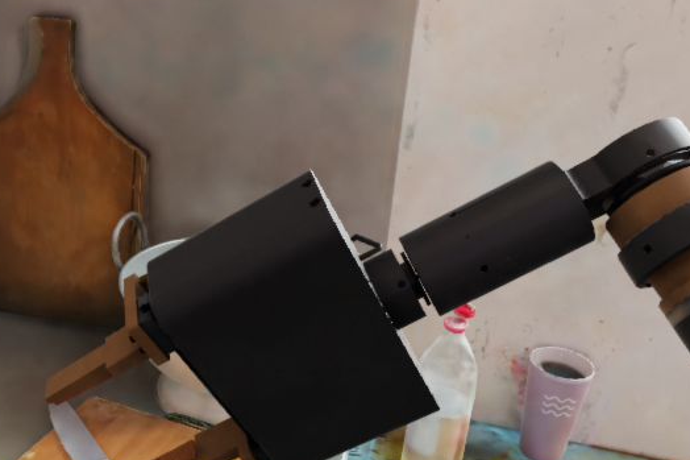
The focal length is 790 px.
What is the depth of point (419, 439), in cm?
101.3
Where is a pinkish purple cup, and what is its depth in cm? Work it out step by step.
Location: (552, 373)
Endpoints: (526, 458), (567, 349)
Span in the image = √((567 − 526)² + (458 − 349)²) = 116 px
Physical span ≈ 16.8 cm
Depth = focal length × physical span ÷ span in the image = 790 × 16.8 ÷ 116 = 114.4 cm
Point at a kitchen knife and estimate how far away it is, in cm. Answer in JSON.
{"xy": [83, 443], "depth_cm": 95.2}
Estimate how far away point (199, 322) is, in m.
0.338
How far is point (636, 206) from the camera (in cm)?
33.4
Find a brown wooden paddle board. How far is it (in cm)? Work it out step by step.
Location: (25, 256)
Endpoints: (40, 318), (59, 18)
Span in the image = √((59 − 40)² + (318 − 18)²) = 301 px
Physical span ≈ 46.8 cm
Depth = focal length × physical span ÷ span in the image = 790 × 46.8 ÷ 301 = 122.8 cm
